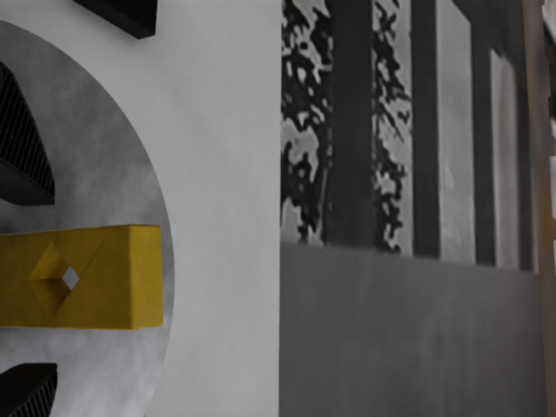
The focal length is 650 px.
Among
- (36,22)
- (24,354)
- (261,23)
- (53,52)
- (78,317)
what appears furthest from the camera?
(261,23)

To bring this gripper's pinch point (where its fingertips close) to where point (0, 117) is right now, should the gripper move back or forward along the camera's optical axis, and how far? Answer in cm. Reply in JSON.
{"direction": "back", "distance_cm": 3.9}

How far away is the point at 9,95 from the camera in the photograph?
169mm

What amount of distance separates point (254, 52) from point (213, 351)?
0.308 metres

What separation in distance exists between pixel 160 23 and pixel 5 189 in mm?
392

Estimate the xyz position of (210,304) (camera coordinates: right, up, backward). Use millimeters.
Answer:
(-60, -85, -580)

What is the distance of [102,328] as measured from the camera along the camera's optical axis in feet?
0.619

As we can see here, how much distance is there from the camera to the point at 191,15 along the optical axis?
587 millimetres

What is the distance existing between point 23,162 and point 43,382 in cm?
6.2

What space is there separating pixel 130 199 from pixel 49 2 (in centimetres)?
23.7

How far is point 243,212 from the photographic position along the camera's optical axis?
63.8 centimetres

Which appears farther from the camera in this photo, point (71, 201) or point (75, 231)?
point (71, 201)

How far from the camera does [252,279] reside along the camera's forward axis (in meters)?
0.643

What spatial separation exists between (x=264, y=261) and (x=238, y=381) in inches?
4.88

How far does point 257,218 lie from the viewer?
0.660 m

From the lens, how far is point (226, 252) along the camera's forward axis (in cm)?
60.7

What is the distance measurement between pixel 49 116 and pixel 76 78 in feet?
0.073

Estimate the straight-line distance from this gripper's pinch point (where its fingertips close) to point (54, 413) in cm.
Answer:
5.9

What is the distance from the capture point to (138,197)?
11.05 inches

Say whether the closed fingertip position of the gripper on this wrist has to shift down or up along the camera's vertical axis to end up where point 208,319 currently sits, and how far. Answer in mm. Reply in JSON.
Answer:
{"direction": "down", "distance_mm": 74}

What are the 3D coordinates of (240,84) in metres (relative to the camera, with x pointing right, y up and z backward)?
(-0.038, 0.123, -0.650)

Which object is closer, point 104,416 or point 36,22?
point 104,416

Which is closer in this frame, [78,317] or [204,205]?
[78,317]

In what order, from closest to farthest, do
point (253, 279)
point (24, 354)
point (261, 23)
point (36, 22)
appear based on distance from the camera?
point (24, 354)
point (36, 22)
point (253, 279)
point (261, 23)

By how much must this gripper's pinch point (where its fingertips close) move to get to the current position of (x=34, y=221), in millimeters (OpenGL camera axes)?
(-13, 18, -29)

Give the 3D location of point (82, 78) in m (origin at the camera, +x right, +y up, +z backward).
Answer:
(-0.077, 0.051, -0.258)

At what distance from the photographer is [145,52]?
0.529 meters
